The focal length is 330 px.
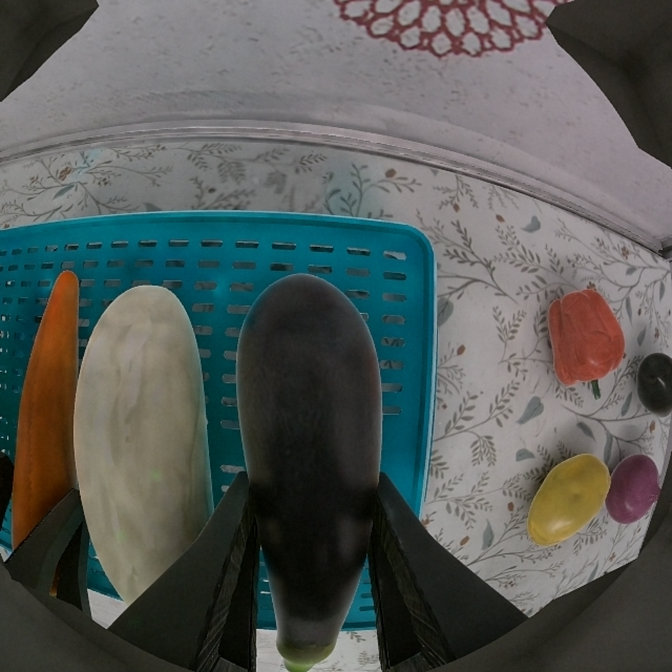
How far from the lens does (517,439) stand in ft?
0.793

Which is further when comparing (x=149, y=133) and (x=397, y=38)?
(x=149, y=133)

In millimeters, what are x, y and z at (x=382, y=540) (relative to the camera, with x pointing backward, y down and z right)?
(-73, 52, 12)

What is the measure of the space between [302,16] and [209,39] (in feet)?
0.251

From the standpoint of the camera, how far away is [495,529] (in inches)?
9.23

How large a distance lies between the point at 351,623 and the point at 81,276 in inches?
8.10

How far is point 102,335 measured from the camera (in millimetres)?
78

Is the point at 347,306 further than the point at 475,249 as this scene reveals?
No

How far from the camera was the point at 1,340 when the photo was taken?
0.111m

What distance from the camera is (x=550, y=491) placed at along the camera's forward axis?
0.678 ft

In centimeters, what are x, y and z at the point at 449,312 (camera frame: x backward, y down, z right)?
(-24.4, -1.8, 8.7)

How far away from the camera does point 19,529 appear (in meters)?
0.071

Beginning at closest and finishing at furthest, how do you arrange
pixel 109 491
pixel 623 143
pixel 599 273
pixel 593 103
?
pixel 109 491 → pixel 593 103 → pixel 623 143 → pixel 599 273

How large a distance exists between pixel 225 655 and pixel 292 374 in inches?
3.29

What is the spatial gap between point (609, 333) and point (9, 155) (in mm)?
671

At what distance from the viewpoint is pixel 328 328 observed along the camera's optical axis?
0.262ft

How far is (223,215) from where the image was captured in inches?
4.89
